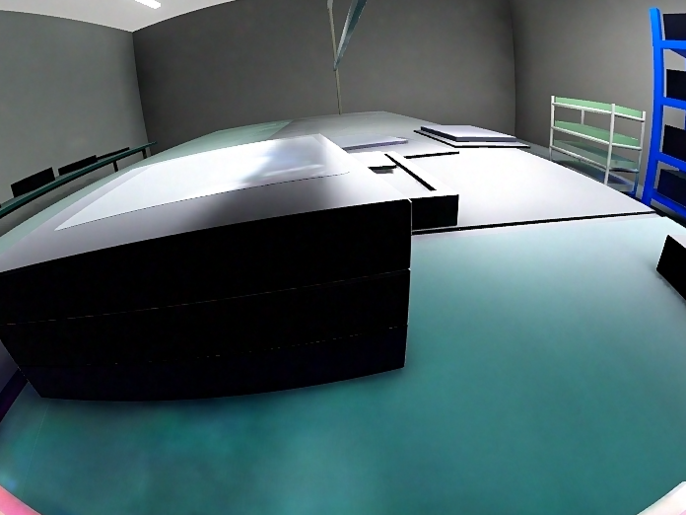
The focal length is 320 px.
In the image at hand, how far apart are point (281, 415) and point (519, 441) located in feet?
0.445

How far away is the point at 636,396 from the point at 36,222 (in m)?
1.331

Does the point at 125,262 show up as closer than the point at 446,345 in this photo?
Yes

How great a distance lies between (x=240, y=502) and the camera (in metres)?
0.119

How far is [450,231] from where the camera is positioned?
0.379m

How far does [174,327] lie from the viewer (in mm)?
150

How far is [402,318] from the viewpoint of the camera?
0.575 ft

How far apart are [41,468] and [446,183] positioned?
0.647 meters

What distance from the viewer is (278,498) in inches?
4.82

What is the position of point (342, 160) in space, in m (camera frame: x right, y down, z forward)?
(0.000, -0.074, 0.238)

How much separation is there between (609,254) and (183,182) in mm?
451

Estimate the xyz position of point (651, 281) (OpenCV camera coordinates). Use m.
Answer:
(0.330, 0.028, 0.229)

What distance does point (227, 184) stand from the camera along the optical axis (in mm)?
202

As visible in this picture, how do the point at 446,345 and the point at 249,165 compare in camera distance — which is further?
the point at 249,165

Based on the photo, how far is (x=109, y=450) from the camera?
13.5cm

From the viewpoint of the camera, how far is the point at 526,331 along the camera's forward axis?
0.687 feet
